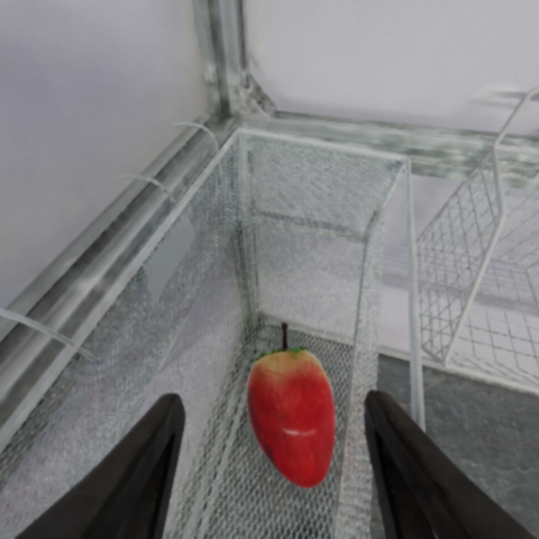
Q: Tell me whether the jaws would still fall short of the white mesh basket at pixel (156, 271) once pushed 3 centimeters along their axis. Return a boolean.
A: True
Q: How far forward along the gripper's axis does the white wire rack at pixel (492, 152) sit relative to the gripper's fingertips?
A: 14.1 centimeters.
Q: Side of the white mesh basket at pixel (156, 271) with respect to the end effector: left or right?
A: Left.
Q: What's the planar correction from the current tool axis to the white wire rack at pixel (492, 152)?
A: Right 15.2 centimeters and up 7.5 centimeters.
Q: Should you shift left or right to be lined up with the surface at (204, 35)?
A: Left.
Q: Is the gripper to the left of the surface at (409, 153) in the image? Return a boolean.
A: True
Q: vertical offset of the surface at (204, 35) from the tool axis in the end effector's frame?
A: Up 14.8 centimeters.
